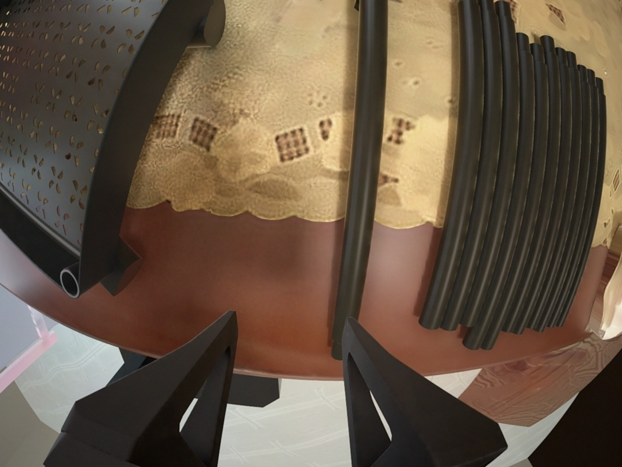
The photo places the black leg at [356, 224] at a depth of 5.7 in.
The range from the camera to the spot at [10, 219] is 4.3 in.
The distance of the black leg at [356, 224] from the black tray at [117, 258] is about 5.9 in.
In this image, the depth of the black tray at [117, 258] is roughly 5.5 in.
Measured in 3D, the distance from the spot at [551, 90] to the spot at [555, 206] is 3.5 in.
